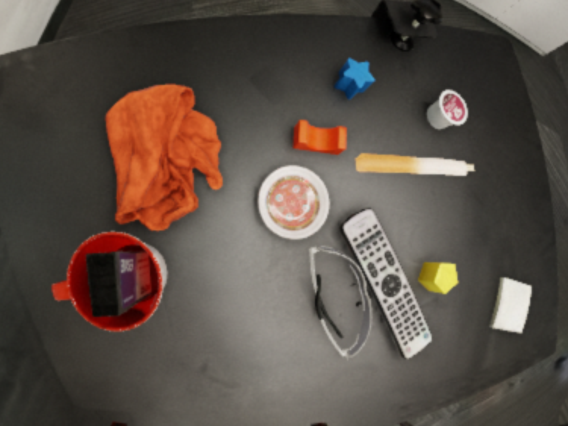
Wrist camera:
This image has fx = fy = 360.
What's the as-the-crow-flies distance from the clear safety glasses near (355, 349) to the remote control near (370, 258)?
1) 498 mm
2) 240 mm
3) 115 mm
=> 3
Depth reading at the clear safety glasses near (355, 349)?
1) 273 mm
2) 428 mm
=> 2
Pick the farther one: the small dish near (303, 196) or the black eraser near (115, 270).
1) the small dish
2) the black eraser
=> 1
How far from the camera would you say the orange cloth near (184, 138) is?
1) 211 mm
2) 1539 mm
3) 793 mm
4) 409 mm
=> 4
depth from camera for the remote control near (370, 258)
1) 434 mm
2) 776 mm
3) 242 mm
=> 1
Of the two, the spot at pixel (458, 408) and the spot at pixel (84, 397), which is closest to the camera?
1) the spot at pixel (84, 397)
2) the spot at pixel (458, 408)
=> 1
Which one's nearer, the spot at pixel (118, 203) or the spot at pixel (532, 196)?
1) the spot at pixel (532, 196)
2) the spot at pixel (118, 203)
=> 2
